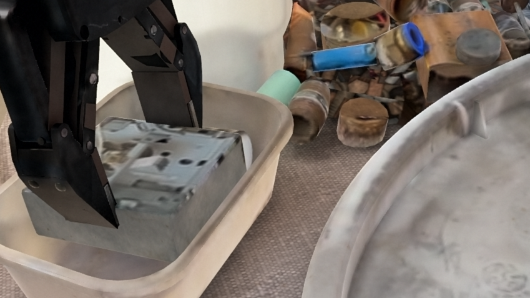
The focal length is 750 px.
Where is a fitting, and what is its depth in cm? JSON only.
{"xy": [396, 44], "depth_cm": 42.0}
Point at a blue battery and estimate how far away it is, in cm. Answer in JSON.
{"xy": [327, 62], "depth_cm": 42.7}
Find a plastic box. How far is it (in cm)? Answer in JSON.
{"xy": [169, 295], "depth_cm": 30.1}
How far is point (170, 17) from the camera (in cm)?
35.0
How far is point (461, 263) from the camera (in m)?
0.325
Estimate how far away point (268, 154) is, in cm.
34.7
